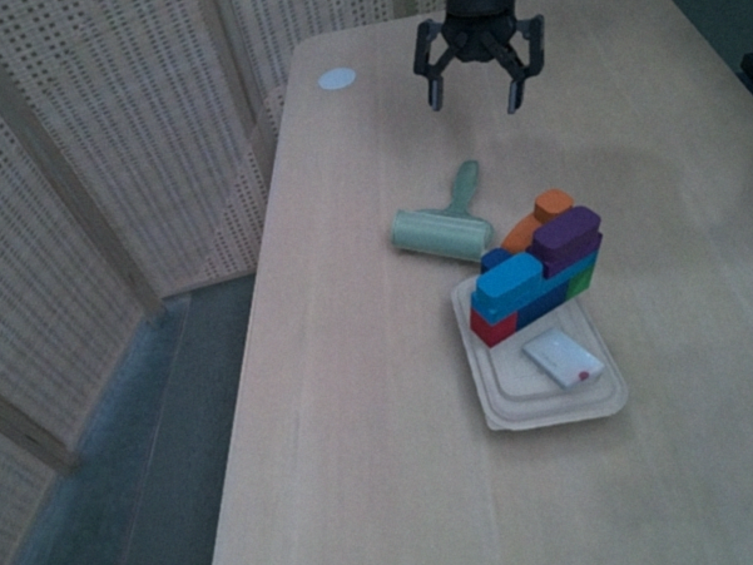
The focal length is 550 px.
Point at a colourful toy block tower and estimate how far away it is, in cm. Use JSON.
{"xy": [534, 274], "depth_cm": 49.3}
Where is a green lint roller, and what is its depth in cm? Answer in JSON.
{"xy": [435, 234], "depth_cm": 66.8}
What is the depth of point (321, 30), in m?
1.341
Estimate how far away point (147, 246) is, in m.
1.553
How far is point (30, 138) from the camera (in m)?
1.234
